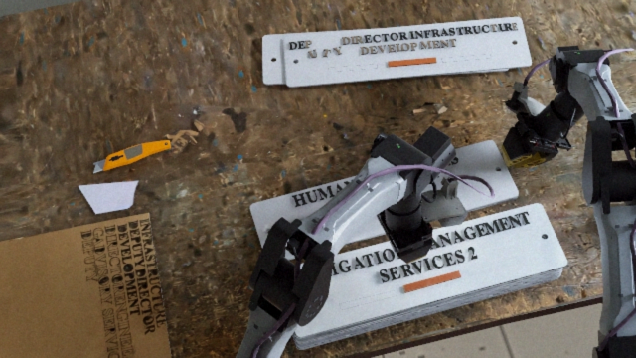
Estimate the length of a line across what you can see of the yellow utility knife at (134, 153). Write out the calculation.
True size ≈ 14.3 cm
Edges: (95, 167), (169, 142)
Apparent size = √((169 − 95)² + (167 − 142)²) = 78 px
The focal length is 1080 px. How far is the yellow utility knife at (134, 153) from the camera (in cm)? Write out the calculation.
Depth = focal length × true size ÷ apparent size = 1080 × 14.3 ÷ 78 = 198.0 cm
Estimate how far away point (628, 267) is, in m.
1.601
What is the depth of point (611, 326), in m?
1.605
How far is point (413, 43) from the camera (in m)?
2.113
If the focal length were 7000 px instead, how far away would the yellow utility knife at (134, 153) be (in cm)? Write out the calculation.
Depth = focal length × true size ÷ apparent size = 7000 × 14.3 ÷ 78 = 1283.3 cm
